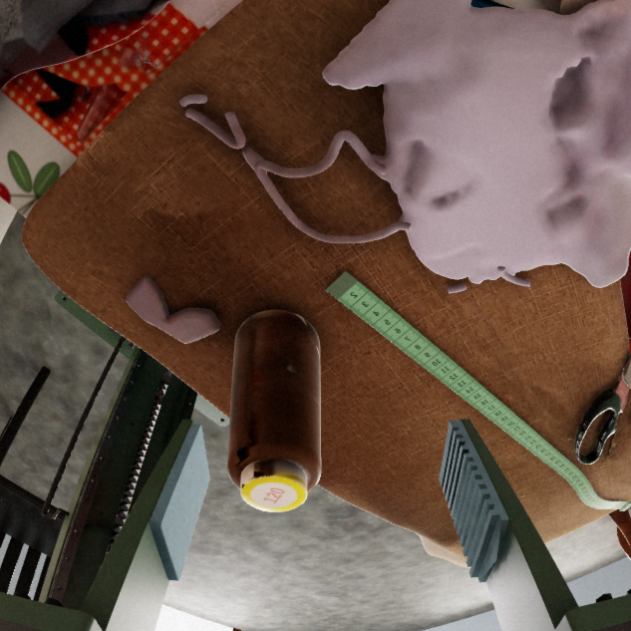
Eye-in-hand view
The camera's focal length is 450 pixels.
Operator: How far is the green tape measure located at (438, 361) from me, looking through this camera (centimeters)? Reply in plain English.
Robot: The distance between the lens and the green tape measure located at (438, 361) is 29.9 centimetres.
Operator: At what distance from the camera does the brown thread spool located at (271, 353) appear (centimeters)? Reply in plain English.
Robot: The brown thread spool located at (271, 353) lies at roughly 24.3 centimetres from the camera.
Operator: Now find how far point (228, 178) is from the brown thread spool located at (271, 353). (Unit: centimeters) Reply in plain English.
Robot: The actual distance between the brown thread spool located at (271, 353) and point (228, 178) is close to 9.7 centimetres.
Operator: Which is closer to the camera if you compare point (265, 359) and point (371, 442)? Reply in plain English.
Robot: In the depth comparison of point (265, 359) and point (371, 442), the closer one is point (265, 359).
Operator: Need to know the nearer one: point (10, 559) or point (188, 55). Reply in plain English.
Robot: For point (10, 559) versus point (188, 55), closer to the camera is point (188, 55).
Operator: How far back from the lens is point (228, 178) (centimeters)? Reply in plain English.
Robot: From the look of it, point (228, 178) is 22.8 centimetres from the camera.
